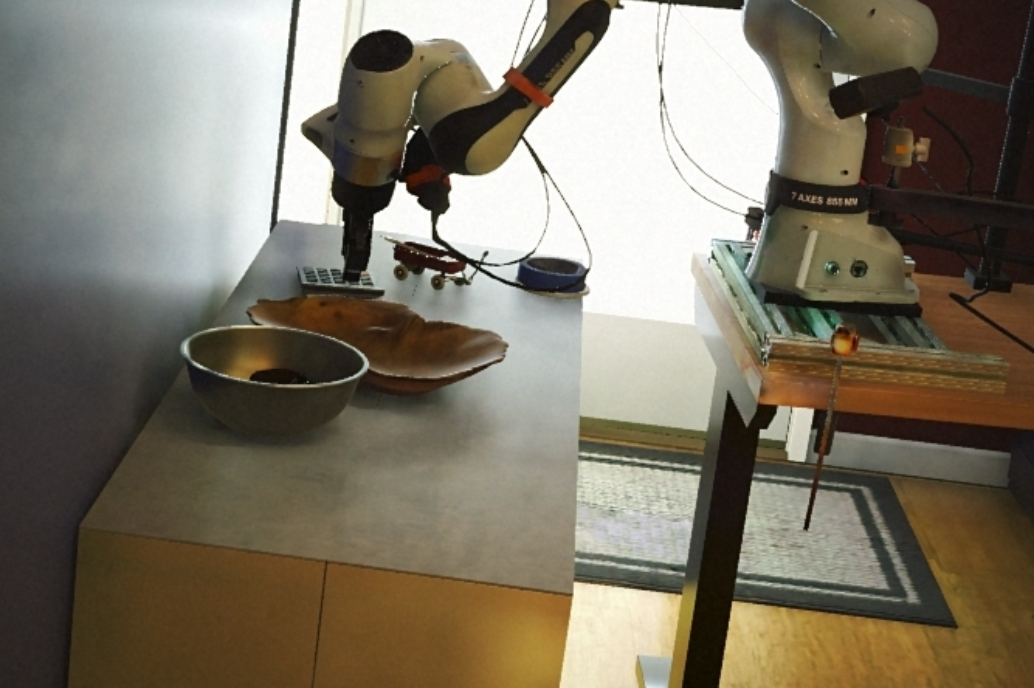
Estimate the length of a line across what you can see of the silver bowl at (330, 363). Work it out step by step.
Actual size ≈ 16.9 cm
Opposite edges: (190, 381), (357, 381)
Apparent size = 357 − 190 = 167 px
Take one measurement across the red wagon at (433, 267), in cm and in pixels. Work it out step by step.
Actual size ≈ 11.4 cm
Opposite edges: (393, 258), (472, 277)
Apparent size = √((472 − 393)² + (277 − 258)²) = 81 px
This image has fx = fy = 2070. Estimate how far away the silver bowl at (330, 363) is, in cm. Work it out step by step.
Distance = focal length × actual size ÷ apparent size = 2070 × 16.9 ÷ 167 = 209.5 cm
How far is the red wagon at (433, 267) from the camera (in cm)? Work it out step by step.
Distance = focal length × actual size ÷ apparent size = 2070 × 11.4 ÷ 81 = 291.3 cm
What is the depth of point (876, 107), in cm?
188.4
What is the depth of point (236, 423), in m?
2.09
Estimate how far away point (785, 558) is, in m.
3.97
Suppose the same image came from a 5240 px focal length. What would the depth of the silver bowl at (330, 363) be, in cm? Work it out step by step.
Distance = focal length × actual size ÷ apparent size = 5240 × 16.9 ÷ 167 = 530.3 cm
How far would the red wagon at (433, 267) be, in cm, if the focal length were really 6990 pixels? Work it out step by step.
Distance = focal length × actual size ÷ apparent size = 6990 × 11.4 ÷ 81 = 983.8 cm
